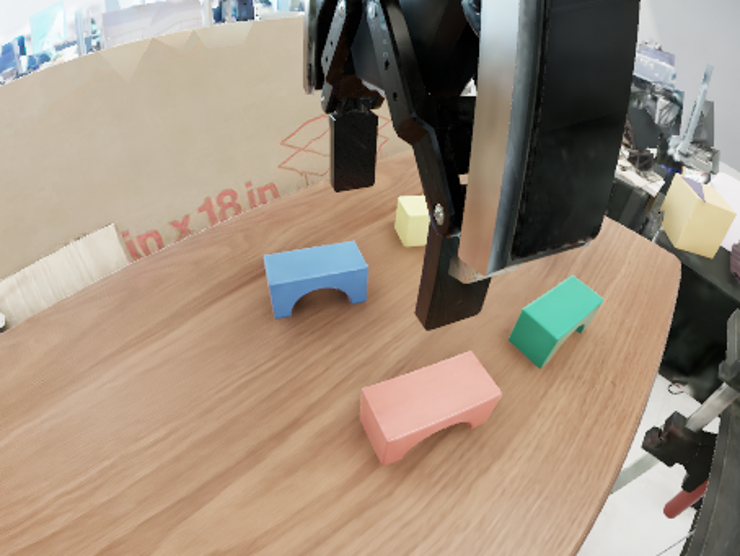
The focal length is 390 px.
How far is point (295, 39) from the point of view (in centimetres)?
31.4

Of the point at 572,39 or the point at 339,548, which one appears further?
the point at 339,548

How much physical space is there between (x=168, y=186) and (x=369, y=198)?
18.1 centimetres

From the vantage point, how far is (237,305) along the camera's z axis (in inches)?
9.50

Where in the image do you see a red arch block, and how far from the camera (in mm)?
(401, 411), 160 mm

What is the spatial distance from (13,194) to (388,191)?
1.084ft

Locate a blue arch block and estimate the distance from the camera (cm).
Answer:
(284, 292), 22.2 cm

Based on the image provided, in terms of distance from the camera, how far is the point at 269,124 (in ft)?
1.089

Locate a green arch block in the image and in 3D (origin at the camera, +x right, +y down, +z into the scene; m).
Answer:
(548, 322), at (0.102, 0.026, 0.203)

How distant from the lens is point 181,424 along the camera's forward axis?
174 millimetres

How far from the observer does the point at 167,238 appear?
0.300 meters

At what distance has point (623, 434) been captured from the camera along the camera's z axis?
17.7 centimetres

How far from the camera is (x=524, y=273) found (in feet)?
0.928

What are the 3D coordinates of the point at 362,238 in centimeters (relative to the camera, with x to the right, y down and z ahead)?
(-0.6, -3.1, 30.4)

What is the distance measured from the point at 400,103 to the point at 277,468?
0.162 metres

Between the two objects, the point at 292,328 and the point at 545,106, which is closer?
the point at 545,106

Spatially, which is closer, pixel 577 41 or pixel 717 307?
pixel 577 41

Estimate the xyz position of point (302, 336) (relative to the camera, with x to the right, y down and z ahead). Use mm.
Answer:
(-40, 35, 226)

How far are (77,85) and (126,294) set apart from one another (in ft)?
0.534

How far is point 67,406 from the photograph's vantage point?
168 millimetres
